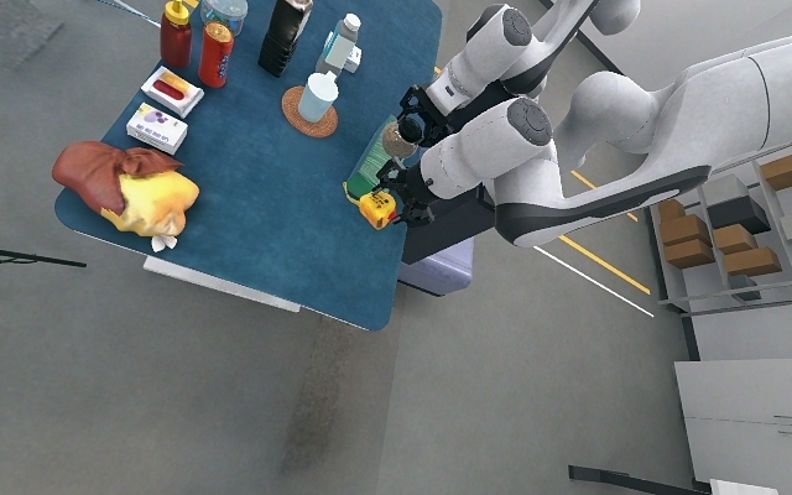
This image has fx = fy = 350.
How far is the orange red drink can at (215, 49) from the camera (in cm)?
77.7
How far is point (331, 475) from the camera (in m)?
1.383
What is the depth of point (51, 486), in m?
0.988
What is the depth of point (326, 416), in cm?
144.0
